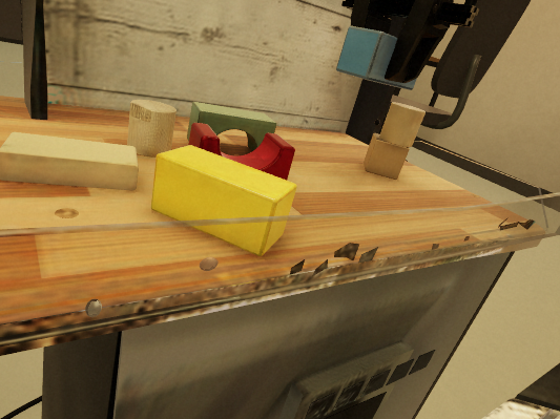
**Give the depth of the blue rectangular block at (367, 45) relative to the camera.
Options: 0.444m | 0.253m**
0.253m

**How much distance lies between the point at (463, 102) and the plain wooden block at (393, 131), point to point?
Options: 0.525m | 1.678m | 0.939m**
1.678m

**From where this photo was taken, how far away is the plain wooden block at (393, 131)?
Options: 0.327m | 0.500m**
0.327m

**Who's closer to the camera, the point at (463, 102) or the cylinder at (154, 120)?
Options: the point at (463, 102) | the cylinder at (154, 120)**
the cylinder at (154, 120)

